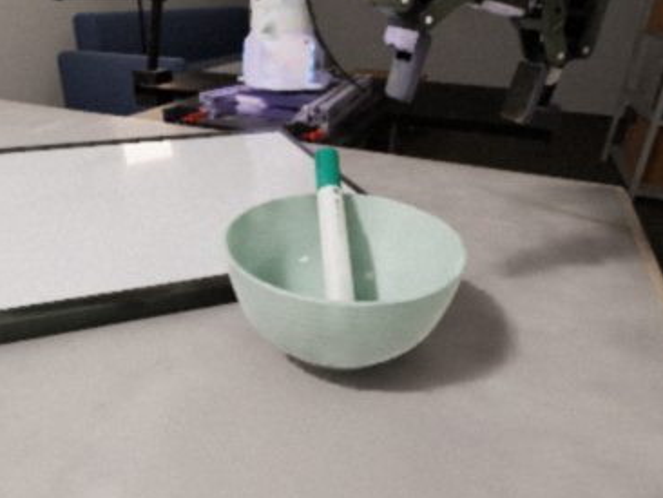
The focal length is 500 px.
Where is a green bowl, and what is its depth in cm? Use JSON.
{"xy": [279, 243], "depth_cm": 37.2}
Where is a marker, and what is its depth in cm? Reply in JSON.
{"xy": [336, 268], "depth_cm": 32.5}
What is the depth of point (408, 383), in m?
0.301
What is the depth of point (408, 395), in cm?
29.2
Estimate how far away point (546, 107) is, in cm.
100.0
